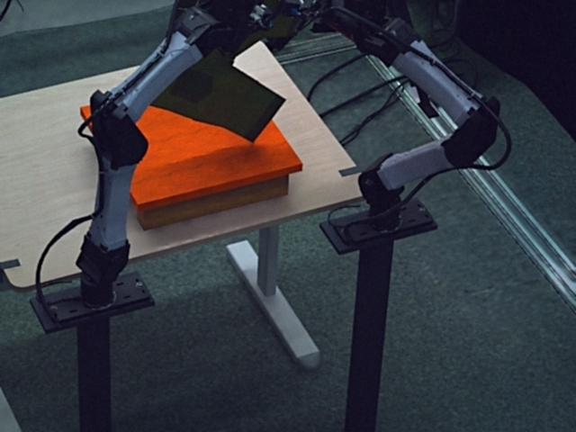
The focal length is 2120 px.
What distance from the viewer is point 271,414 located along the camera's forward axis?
4817 mm

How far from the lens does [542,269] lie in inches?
205.34

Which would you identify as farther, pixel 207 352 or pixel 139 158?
pixel 207 352

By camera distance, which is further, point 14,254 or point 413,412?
point 413,412

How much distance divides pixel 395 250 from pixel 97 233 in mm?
1415

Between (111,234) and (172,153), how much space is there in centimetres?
39.9

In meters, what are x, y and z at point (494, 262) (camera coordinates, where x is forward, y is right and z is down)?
(5.248, 0.511, 0.115)

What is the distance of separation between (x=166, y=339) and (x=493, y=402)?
2.555 ft

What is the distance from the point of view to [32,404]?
4810 mm

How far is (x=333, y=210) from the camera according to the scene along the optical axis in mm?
4302

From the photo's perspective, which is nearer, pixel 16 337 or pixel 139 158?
pixel 139 158

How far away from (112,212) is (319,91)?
1870 mm

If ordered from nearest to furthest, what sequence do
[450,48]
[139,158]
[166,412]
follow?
[139,158]
[166,412]
[450,48]

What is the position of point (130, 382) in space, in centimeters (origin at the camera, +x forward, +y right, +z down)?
(487.6, -36.1, 38.4)

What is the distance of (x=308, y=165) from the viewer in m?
4.478

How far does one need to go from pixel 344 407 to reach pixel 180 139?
2.737ft

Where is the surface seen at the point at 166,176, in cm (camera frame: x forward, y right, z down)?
(428.2, -24.4, -7.9)

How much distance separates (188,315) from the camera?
5056 mm

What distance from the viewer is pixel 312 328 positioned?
16.530ft

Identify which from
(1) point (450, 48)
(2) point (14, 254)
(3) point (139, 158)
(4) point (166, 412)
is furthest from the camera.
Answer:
(1) point (450, 48)

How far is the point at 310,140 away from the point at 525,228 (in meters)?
0.972

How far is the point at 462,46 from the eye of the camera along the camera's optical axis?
594.2 centimetres

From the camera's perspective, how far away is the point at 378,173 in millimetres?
4209
